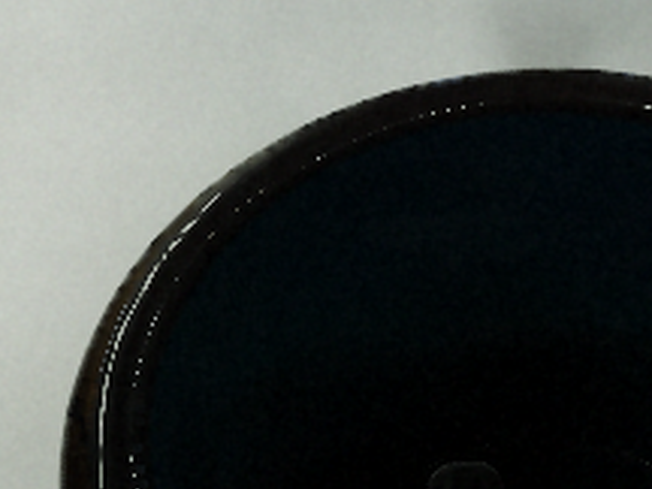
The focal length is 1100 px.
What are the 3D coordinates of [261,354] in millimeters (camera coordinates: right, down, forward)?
(-9, 15, 157)

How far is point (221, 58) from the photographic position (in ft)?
1.116

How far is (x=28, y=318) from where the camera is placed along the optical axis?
0.272 m

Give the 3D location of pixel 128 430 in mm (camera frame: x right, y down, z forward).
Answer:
(-21, 19, 120)

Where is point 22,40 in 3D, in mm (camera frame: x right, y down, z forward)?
(-98, -67, 366)

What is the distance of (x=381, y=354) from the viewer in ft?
0.587

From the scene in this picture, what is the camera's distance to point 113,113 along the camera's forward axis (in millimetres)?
328

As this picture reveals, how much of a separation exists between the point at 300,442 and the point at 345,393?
1.1 centimetres

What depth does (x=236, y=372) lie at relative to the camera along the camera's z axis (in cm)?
15.2

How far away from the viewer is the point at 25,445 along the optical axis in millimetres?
244

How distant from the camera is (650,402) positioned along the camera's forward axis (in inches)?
7.27

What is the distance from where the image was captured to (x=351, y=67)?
12.82 inches

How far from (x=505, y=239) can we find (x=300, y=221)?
3.5 cm

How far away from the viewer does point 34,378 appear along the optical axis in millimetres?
257

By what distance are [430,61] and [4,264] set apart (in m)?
0.130
